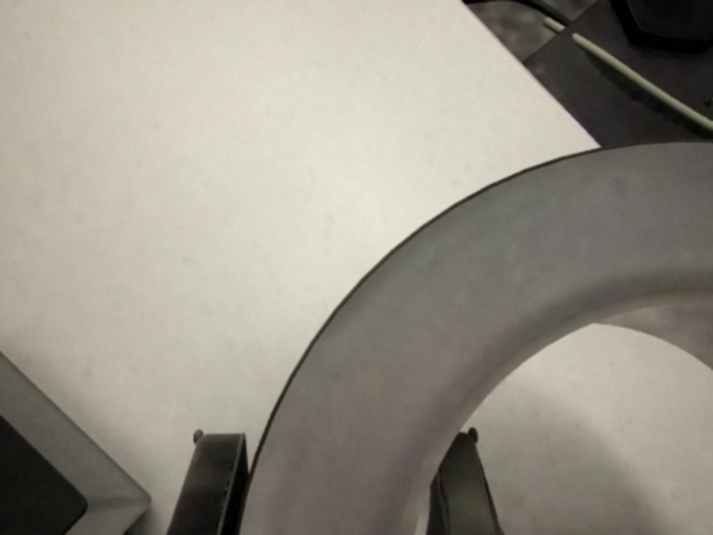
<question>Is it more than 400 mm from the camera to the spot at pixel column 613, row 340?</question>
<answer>no</answer>
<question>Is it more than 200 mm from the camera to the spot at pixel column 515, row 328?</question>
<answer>no</answer>
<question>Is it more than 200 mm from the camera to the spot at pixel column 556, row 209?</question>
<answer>no</answer>
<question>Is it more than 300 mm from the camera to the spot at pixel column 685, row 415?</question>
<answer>no</answer>
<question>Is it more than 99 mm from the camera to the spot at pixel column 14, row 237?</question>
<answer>yes</answer>
